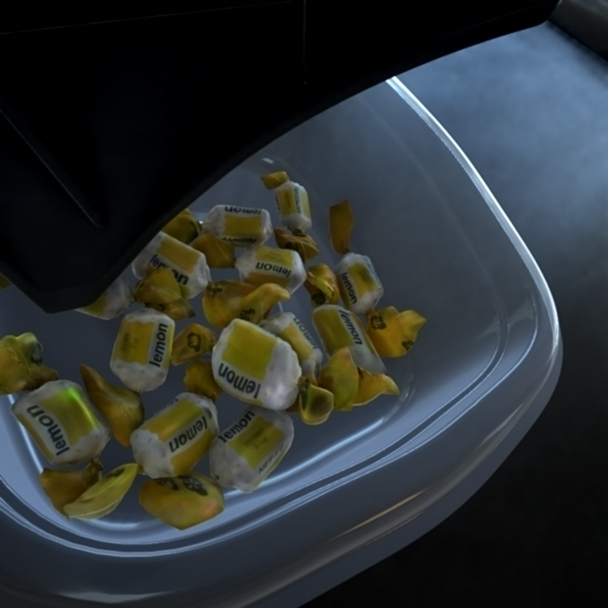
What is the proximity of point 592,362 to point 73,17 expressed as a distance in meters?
0.25

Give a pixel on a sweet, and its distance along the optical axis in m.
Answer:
(392, 337), 0.158 m

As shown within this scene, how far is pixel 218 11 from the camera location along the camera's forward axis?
0.213 ft

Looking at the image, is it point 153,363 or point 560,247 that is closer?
point 153,363

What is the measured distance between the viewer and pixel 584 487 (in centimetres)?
17.5

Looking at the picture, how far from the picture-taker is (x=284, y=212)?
17.8 centimetres

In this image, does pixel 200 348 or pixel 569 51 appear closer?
pixel 200 348

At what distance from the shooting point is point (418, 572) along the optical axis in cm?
13.4

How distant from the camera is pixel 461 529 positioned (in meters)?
0.15

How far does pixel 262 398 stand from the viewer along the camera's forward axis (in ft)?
0.40

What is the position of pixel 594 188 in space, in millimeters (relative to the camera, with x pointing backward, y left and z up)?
(-325, -213, 85)

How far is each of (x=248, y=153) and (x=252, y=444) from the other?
0.08m

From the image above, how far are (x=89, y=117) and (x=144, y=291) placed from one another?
0.218ft

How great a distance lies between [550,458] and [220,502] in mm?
136

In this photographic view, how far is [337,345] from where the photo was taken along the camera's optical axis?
0.16m

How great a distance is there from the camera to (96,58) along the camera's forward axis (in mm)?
66

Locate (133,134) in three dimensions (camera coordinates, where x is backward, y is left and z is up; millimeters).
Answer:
(-77, 30, 30)

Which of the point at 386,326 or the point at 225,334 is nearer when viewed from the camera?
the point at 225,334
